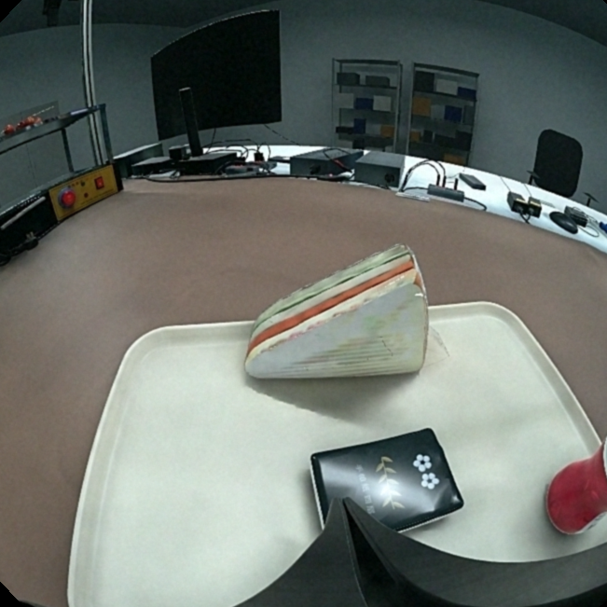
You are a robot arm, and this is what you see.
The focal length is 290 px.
Estimate the camera's range to the machine @ column 15, row 231. About 441 mm from the camera.
Which is farther out, the red gum bottle @ column 573, row 498 or the point at column 255, row 51? I'd go with the point at column 255, row 51.
I want to know how far the wrapped sandwich @ column 370, row 303 is from the camera. 147 mm from the camera.
Is the point at column 584, row 339 nearer to the camera than the point at column 427, row 192, or the other way round? The point at column 584, row 339 is closest.
Which is the closer of the two, the point at column 434, row 450 or the point at column 63, row 255? Closer: the point at column 434, row 450
The point at column 584, row 339 is how far from the point at column 126, row 388? They're about 471 mm apart.
Please determine whether the point at column 126, row 388 is closer to the camera than the point at column 261, row 158. (Y/N) Y
